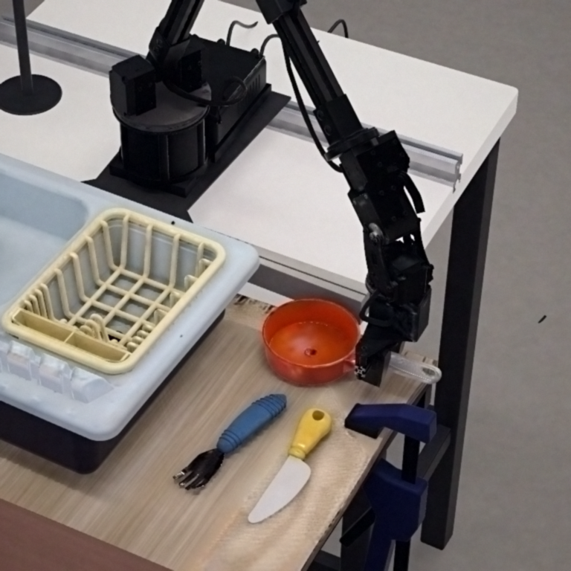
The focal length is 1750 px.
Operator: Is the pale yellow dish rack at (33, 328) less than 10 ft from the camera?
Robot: yes
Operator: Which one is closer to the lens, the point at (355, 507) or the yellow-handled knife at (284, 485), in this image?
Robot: yellow-handled knife at (284, 485)
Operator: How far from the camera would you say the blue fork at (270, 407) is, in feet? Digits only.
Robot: 5.1
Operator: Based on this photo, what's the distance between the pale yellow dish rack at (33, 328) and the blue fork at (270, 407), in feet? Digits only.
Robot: 0.7
